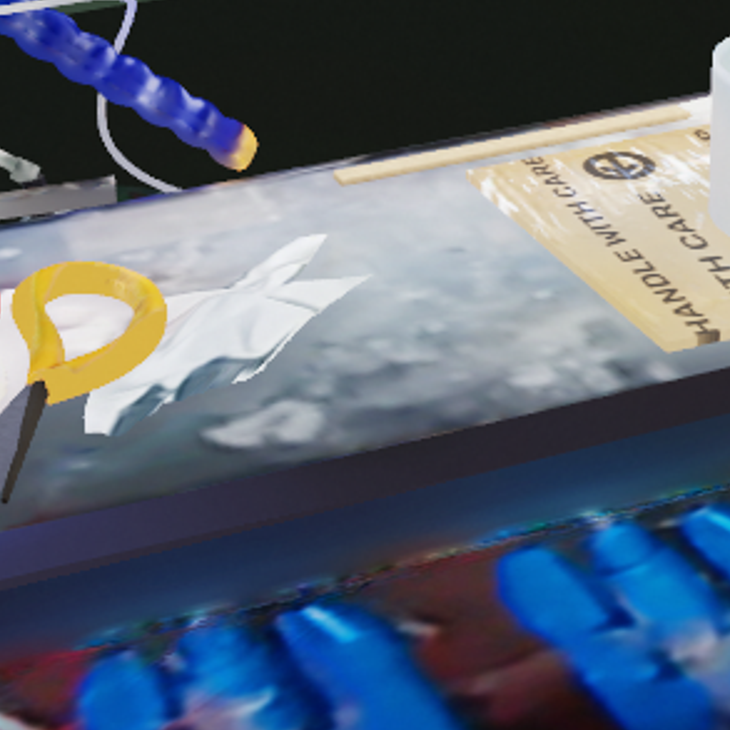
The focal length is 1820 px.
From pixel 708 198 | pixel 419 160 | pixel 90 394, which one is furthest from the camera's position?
pixel 419 160

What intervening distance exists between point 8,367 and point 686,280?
0.244 metres

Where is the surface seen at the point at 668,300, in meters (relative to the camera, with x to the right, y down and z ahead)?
(0.107, -0.023, 0.647)

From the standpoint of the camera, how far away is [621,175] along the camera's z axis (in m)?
0.749

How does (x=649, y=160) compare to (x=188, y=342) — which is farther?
(x=649, y=160)

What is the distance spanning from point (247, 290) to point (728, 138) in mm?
186

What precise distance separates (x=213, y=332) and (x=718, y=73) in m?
0.212

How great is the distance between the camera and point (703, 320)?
0.632 meters

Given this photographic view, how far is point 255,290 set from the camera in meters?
0.657

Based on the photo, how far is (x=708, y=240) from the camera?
0.689m

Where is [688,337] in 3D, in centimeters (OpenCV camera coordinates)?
(11.0, -0.9, 62.1)

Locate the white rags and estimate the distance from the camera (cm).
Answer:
(250, 317), 62.9 cm

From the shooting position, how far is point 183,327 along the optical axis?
0.640 meters

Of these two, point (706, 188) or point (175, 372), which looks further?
point (706, 188)

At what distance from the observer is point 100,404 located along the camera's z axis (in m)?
0.600

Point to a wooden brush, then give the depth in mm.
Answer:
(526, 143), 784 mm

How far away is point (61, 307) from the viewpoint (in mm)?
670

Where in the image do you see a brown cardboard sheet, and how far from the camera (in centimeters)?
(654, 252), 68.2 centimeters

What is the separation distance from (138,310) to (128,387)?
3.8 cm

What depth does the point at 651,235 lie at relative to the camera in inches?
27.40
